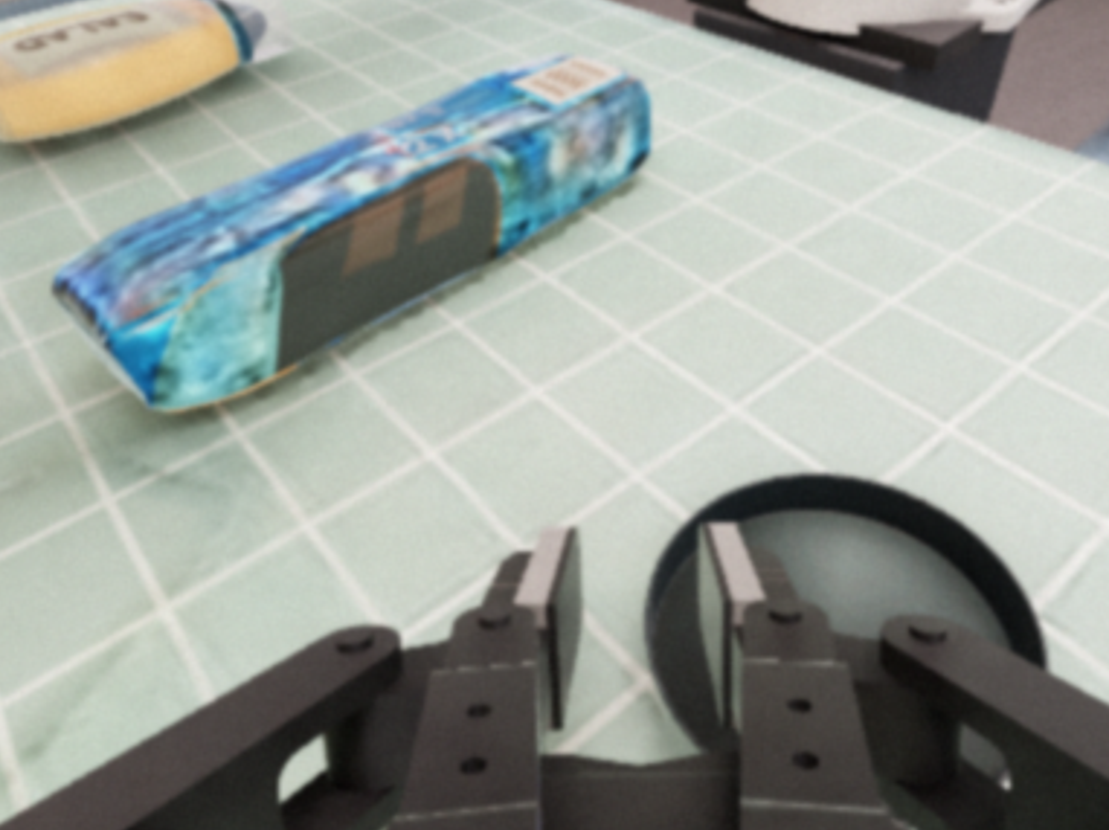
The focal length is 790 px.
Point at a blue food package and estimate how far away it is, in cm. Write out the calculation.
Location: (402, 184)
Edges: (90, 349), (649, 113)
Apparent size = √((649 - 90)² + (349 - 113)²) = 607 px
Actual size ≈ 20.9 cm
Distance = focal length × actual size / apparent size = 790 × 20.9 / 607 = 27.2 cm
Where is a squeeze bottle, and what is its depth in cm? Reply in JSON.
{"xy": [18, 85], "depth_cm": 35.2}
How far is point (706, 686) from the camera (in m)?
0.17
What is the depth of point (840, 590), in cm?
18.8
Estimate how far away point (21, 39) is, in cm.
36.9
